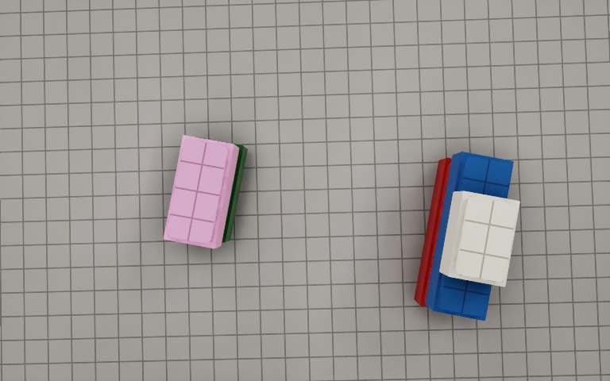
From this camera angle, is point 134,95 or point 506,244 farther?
point 134,95

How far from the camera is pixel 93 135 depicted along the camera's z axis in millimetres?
174

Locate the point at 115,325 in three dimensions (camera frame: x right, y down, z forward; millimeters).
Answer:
(-64, 46, 172)

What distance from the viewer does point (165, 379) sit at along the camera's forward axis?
171 millimetres

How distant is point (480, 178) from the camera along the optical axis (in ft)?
0.487

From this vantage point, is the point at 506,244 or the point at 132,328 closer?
the point at 506,244

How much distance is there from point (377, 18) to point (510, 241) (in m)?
0.087

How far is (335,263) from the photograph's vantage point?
0.563ft

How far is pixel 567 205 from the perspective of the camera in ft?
0.560

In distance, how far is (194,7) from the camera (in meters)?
0.175

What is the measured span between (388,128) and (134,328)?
10.9cm

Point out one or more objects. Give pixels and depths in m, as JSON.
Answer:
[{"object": "red toy brick", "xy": [438, 208], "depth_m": 0.162}, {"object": "pink toy brick", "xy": [206, 158], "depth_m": 0.150}, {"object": "white toy block", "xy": [484, 230], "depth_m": 0.137}]

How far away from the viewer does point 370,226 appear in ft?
0.563

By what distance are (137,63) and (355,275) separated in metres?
0.103

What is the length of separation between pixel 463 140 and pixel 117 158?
4.63 inches

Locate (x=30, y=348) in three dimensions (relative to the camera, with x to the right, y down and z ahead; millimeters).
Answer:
(-93, 54, 173)

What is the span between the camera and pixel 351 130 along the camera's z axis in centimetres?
17.3
